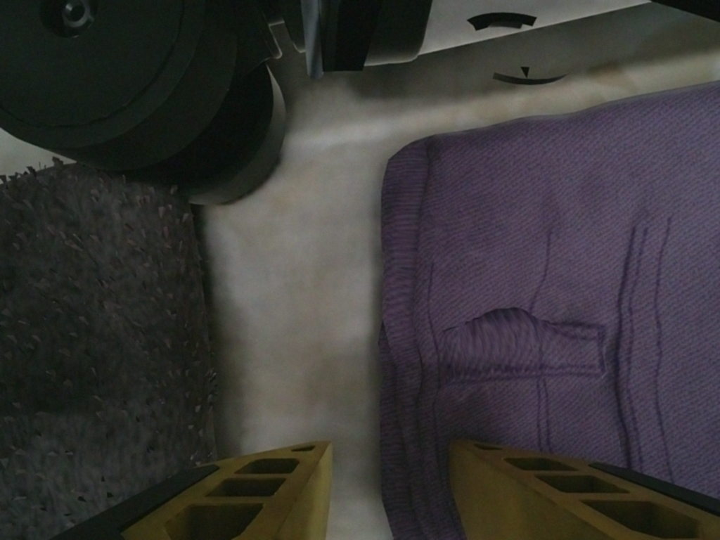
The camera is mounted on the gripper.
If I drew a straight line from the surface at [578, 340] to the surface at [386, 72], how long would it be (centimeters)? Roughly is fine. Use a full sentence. The vector from the surface at [578, 340] to the surface at [386, 72] has a length of 11 cm.
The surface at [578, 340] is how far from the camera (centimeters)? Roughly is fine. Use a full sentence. The depth of the surface at [578, 340] is 8 cm.
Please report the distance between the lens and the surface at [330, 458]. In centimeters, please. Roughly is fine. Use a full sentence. The distance between the lens and the surface at [330, 458] is 8 cm.
